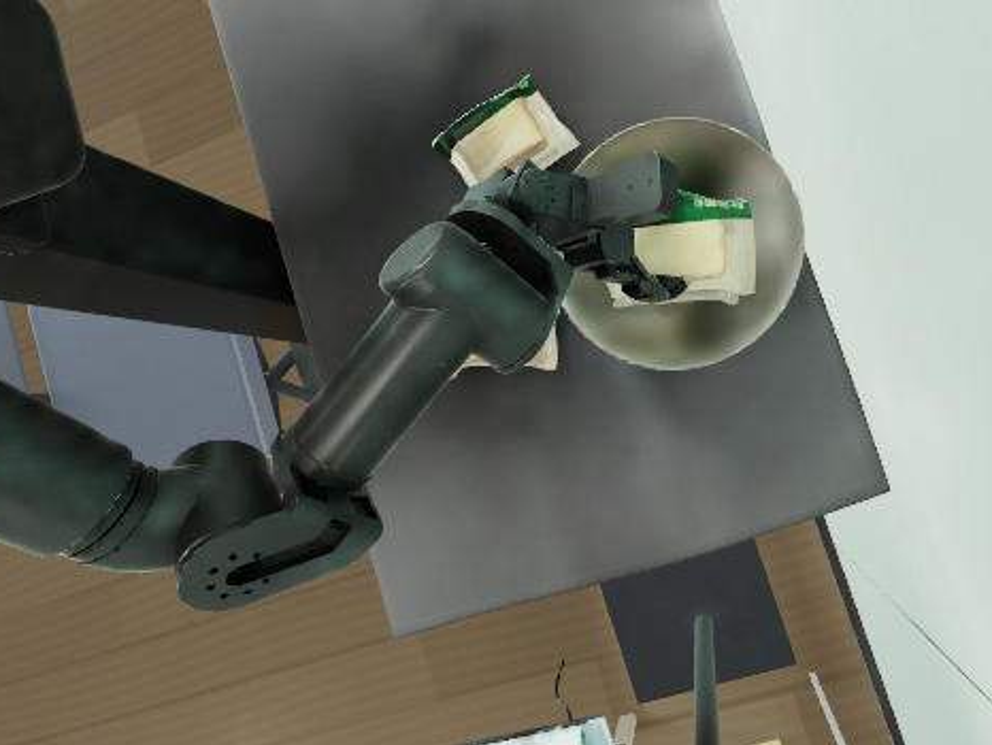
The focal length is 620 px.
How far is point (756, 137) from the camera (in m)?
0.816
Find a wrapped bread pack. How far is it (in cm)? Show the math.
Location: (477, 141)
Endpoints: (453, 165), (548, 107)
Apparent size = √((548 - 453)² + (165 - 107)²) = 111 px
Real size ≈ 14.8 cm
Distance = focal length · real size / apparent size = 620 · 14.8 / 111 = 82.7 cm
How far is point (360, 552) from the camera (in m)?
0.498
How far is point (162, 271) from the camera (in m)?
0.775
